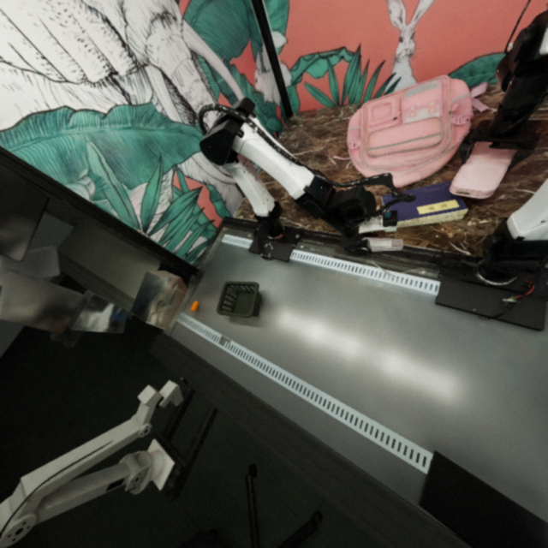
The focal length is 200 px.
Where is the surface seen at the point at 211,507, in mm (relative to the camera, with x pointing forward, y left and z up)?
(1143, 353, -1326)

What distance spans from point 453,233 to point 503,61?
1.186ft

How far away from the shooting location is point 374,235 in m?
0.641

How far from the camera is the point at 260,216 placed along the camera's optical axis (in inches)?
25.20

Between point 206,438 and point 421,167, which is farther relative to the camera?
point 206,438

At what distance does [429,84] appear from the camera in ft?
2.341

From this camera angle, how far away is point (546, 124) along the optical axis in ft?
1.916

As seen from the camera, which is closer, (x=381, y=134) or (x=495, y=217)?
(x=495, y=217)

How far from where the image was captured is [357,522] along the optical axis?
407 millimetres

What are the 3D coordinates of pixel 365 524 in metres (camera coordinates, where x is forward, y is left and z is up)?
(0.407, -0.184, -0.507)

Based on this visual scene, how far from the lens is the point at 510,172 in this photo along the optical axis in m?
0.567

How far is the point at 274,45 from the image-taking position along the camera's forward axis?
0.898m

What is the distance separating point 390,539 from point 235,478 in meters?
1.115

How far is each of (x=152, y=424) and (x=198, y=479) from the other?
52.5 cm

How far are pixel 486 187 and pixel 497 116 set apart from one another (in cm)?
14.5

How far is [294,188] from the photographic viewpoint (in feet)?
1.505
